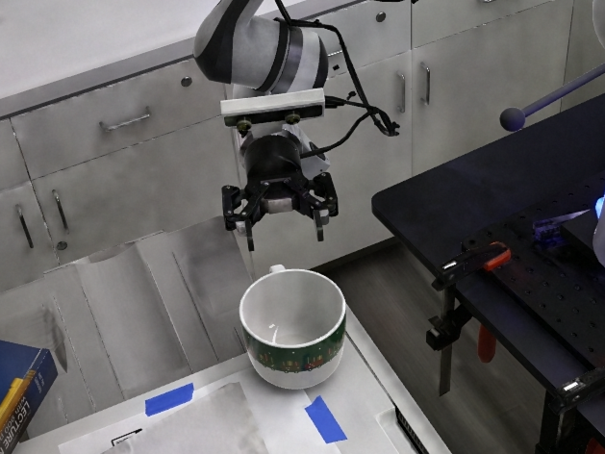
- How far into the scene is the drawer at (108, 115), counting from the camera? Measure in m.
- roughly 1.99 metres
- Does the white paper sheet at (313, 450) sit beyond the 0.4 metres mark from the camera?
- yes
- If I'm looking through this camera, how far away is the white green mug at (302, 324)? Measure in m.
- roughly 1.18 metres
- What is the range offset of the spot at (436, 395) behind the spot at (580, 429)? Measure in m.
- roughly 1.28 metres
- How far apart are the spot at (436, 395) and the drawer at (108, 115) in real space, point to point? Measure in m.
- roughly 1.01 metres
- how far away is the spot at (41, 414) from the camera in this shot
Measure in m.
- roughly 1.20 metres
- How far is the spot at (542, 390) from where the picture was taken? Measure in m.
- roughly 2.31 metres
